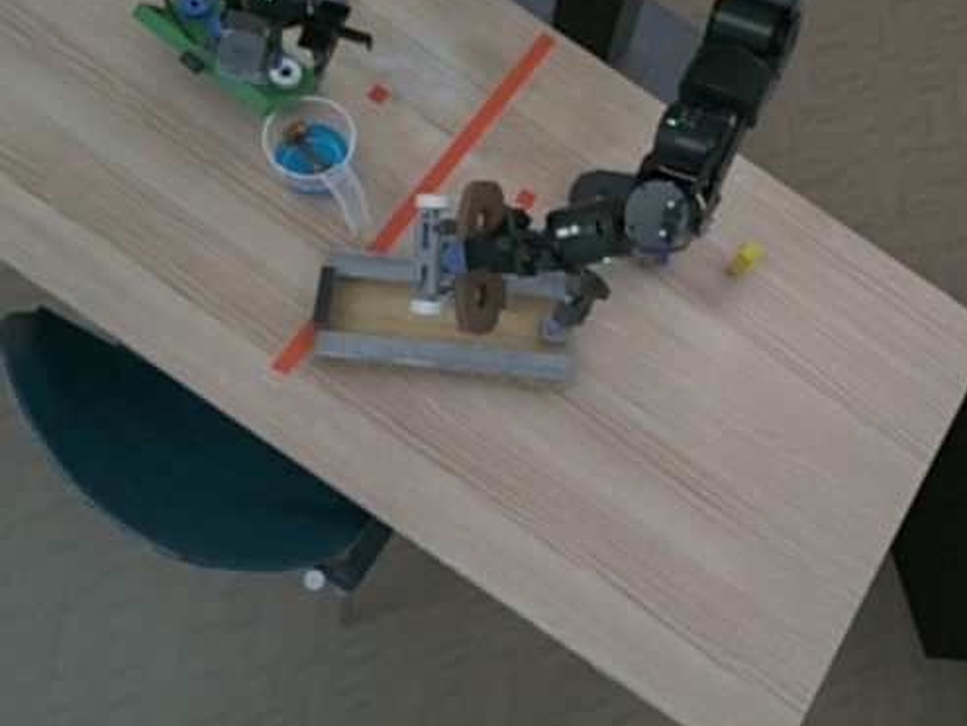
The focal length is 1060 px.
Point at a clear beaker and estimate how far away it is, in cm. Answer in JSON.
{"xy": [332, 122], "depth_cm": 114.2}
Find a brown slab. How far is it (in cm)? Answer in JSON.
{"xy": [475, 201], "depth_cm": 96.3}
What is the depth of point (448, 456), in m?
1.10
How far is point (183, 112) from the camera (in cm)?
116.0
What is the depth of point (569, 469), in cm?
112.7
